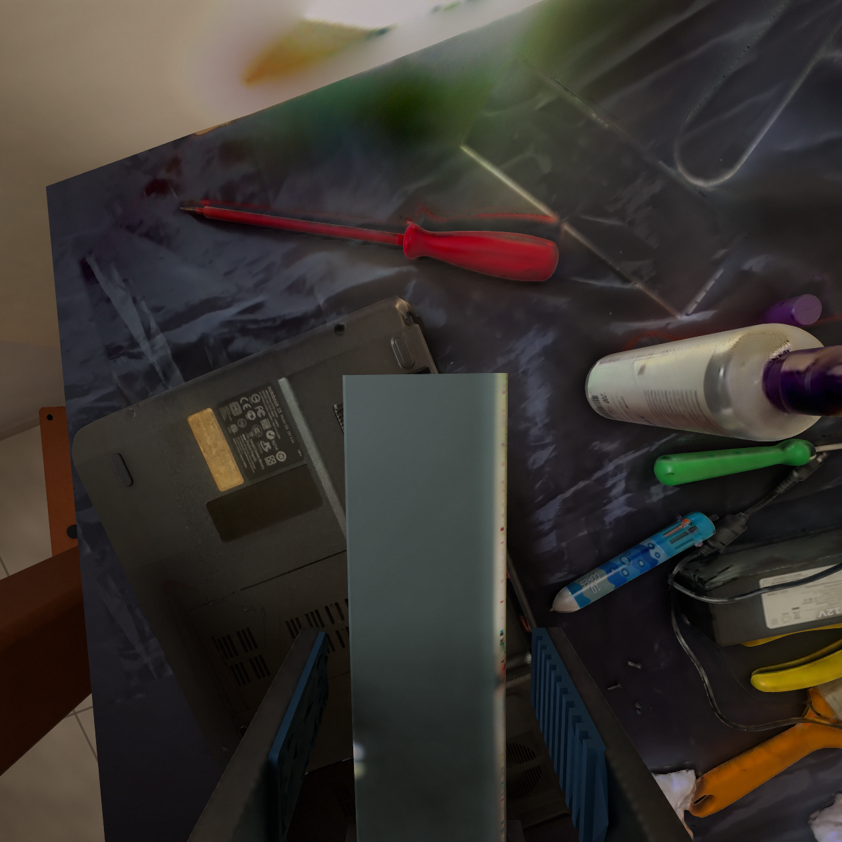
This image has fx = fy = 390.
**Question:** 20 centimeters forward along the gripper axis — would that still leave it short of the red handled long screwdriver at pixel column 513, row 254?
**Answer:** No.

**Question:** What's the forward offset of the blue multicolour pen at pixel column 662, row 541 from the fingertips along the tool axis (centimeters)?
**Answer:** 15.3 centimeters.

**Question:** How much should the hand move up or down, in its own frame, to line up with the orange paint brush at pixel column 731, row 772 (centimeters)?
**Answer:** 20.8 centimeters down.

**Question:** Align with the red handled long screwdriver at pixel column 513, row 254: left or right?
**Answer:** Right.

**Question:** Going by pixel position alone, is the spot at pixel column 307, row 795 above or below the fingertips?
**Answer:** Below.

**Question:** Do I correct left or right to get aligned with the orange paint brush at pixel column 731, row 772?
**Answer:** Right.

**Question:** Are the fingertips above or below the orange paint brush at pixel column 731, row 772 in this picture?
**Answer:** Above.

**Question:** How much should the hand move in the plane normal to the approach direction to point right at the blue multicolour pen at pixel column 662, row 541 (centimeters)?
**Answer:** 16.9 centimeters to the right and 2.4 centimeters down.

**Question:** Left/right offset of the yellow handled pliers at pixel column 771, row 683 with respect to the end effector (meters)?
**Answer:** 0.257 meters to the right.

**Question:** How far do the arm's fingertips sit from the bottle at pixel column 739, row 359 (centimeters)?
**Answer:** 15.8 centimeters.

